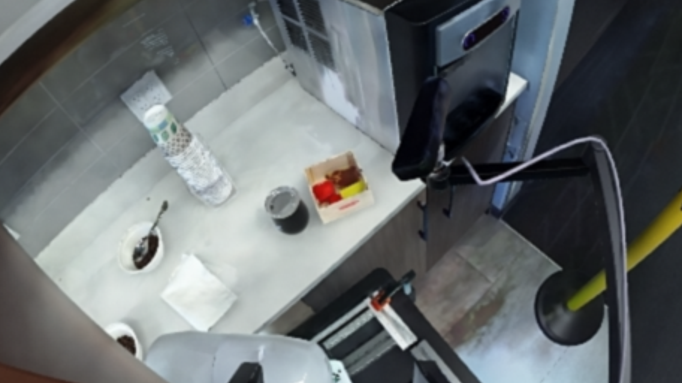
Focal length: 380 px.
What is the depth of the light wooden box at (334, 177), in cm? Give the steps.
Physical size ~ 14.9 cm
Edge pixels: (327, 158), (349, 213)
Size in the image = sqrt((349 - 327)**2 + (213 - 158)**2) = 59 px
Distance from the camera = focal length * physical size / size in the image = 380 * 14.9 / 59 = 96.0 cm
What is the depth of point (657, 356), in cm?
113.3
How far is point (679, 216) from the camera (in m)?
0.64
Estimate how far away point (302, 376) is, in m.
0.37
